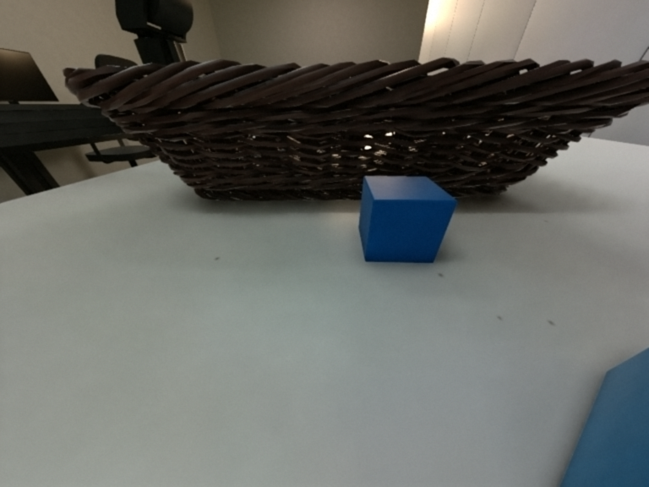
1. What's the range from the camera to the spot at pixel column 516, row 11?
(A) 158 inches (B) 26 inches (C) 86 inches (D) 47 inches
B
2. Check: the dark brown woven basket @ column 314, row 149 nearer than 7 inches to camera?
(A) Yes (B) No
A
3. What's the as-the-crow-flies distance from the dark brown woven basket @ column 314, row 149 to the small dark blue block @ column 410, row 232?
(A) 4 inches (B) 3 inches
B
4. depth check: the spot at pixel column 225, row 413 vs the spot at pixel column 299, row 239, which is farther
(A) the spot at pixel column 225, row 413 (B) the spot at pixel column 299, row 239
B
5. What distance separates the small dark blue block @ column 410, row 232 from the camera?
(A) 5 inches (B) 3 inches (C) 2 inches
B
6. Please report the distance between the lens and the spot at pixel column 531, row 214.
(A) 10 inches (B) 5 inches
B
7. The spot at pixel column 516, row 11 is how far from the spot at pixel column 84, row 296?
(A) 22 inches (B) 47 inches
B
